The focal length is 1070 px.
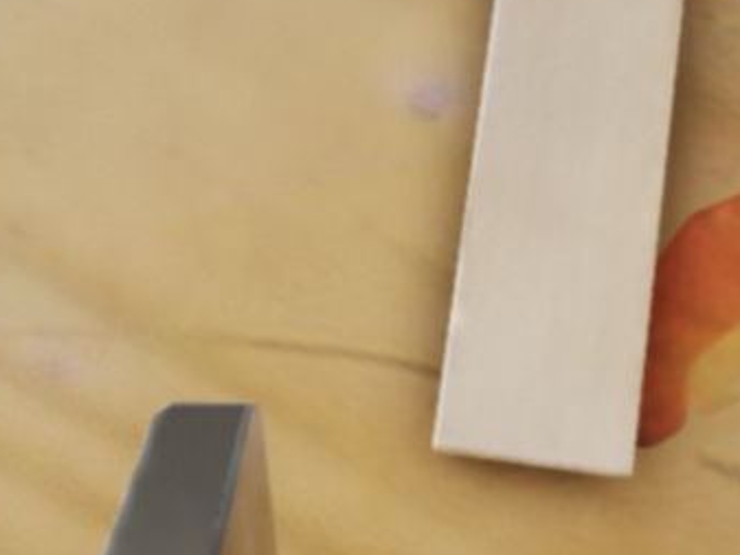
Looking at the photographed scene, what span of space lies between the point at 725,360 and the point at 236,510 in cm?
9.9

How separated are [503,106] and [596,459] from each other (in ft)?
0.151

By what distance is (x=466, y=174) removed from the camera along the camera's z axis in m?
0.151

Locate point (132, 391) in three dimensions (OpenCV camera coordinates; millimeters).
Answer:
(-32, 15, 147)

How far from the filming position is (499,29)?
13.9 cm

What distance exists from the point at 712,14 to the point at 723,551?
7.6 centimetres

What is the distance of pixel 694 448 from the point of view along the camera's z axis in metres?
0.142

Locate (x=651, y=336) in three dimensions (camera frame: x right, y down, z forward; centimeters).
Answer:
(3.9, 0.8, 14.5)

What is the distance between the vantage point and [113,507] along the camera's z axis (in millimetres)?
145

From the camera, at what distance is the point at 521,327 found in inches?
5.19

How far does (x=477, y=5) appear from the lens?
155 mm

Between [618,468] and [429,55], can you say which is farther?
[429,55]

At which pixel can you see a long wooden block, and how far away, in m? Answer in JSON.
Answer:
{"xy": [593, 55], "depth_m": 0.138}

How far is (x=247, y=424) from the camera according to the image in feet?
0.220

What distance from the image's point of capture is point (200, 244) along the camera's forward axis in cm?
15.1

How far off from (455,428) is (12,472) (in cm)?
6.1
